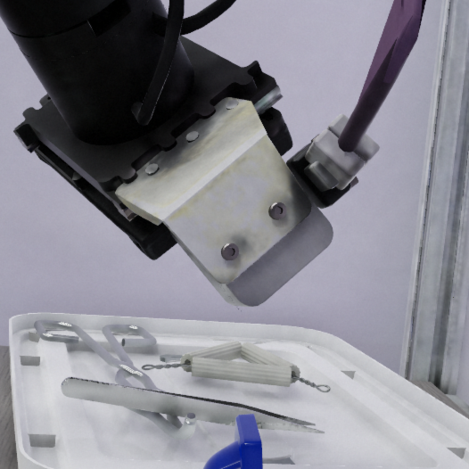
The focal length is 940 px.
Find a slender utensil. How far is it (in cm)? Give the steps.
Position in the image: (161, 404)
Endpoints: (60, 385), (310, 427)
Apparent span = sqrt((310 - 60)**2 + (427 - 385)**2) = 254 px
Actual span ~ 11.7 cm
Depth = focal length * actual span / apparent span = 940 * 11.7 / 254 = 43.3 cm
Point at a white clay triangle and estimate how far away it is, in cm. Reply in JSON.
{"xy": [263, 369], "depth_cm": 51.7}
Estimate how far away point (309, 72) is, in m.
0.68
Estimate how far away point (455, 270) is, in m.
0.66
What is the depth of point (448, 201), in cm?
65.3
